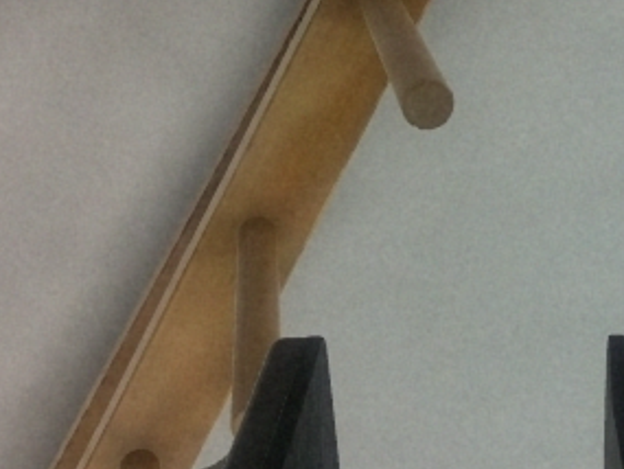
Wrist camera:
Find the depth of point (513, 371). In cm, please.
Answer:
Around 32.7 cm
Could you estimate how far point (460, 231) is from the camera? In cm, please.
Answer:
Around 30.9 cm
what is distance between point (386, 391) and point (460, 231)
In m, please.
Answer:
Around 0.054 m
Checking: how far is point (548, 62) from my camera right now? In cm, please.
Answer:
Around 29.1 cm
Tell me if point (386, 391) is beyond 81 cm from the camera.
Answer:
No
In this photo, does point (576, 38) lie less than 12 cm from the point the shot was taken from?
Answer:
No
